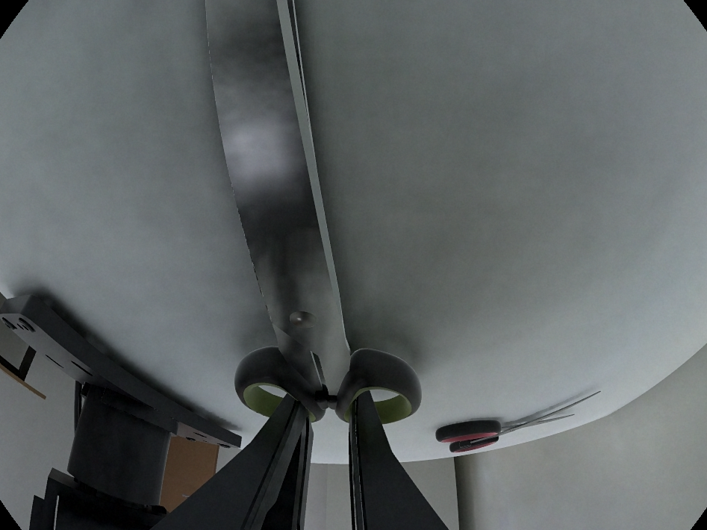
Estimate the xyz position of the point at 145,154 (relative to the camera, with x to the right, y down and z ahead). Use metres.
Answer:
(-0.038, -0.020, 0.041)

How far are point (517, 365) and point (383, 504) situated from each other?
86mm

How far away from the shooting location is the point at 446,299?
7.0 centimetres

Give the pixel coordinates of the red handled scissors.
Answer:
[488,430]

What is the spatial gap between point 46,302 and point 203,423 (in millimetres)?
127

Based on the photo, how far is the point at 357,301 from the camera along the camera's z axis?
0.07 metres

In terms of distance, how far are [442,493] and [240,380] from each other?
1437mm

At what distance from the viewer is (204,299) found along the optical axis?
72 millimetres

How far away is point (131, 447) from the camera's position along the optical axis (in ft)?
0.34

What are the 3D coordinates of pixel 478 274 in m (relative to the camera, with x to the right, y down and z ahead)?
(0.029, 0.002, 0.063)

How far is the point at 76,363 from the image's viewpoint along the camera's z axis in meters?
0.09

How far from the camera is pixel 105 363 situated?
0.10 meters

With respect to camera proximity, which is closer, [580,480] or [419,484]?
[580,480]

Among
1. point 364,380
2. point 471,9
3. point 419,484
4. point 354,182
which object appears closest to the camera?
point 471,9

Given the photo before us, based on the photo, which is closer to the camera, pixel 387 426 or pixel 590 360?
pixel 590 360

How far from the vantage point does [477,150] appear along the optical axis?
0.137 feet

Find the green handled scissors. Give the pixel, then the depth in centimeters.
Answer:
[303, 325], 5.5 centimeters

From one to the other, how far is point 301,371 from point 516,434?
320 mm

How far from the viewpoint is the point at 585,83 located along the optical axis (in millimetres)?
30
